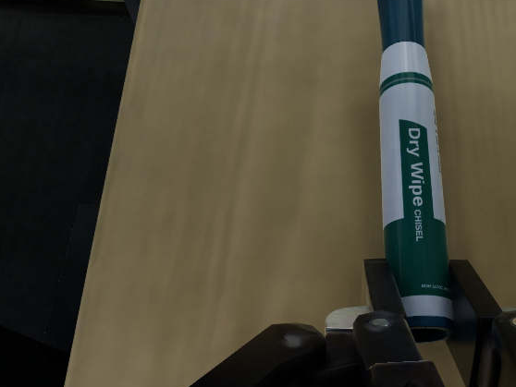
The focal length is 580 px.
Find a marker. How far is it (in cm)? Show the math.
Location: (411, 127)
Opposite edges: (396, 42), (424, 343)
Size in pixels = √((424 − 396)² + (343 − 42)²) = 302 px
Physical size ≈ 9.6 cm
Depth = focal length × physical size ÷ size in pixels = 580 × 9.6 ÷ 302 = 18.4 cm
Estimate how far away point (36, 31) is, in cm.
116.8
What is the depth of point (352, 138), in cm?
22.7
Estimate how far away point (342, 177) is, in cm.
22.2
